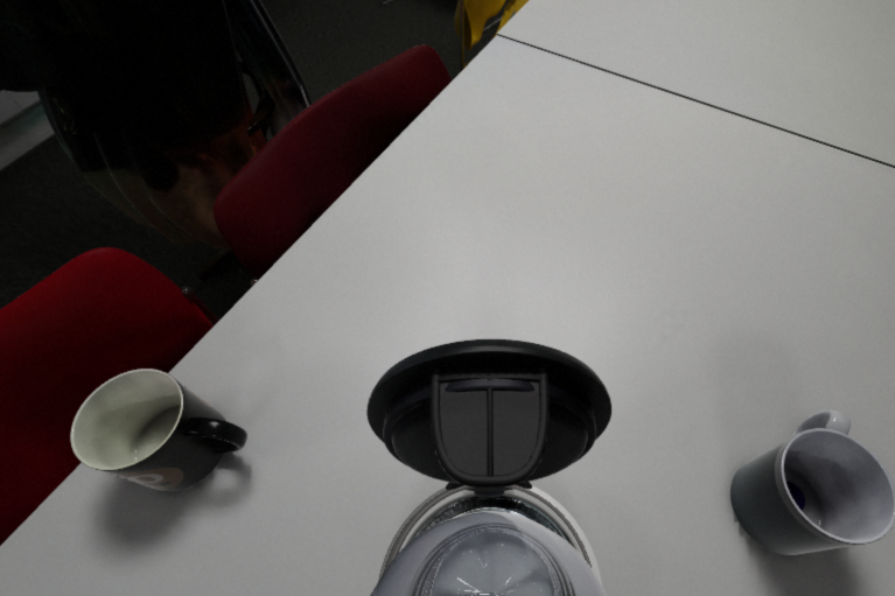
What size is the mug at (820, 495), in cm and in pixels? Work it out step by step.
Actual size ≈ 12.5 cm
Endpoints: (756, 541), (875, 456)
Apparent size = √((875 - 756)² + (541 - 456)²) = 146 px
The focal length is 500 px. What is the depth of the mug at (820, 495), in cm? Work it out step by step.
Depth = focal length × actual size / apparent size = 500 × 12.5 / 146 = 42.8 cm
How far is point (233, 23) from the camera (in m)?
0.89
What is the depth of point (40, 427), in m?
0.61
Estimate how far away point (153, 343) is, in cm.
66.1
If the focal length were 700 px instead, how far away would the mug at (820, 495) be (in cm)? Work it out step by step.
Depth = focal length × actual size / apparent size = 700 × 12.5 / 146 = 59.9 cm
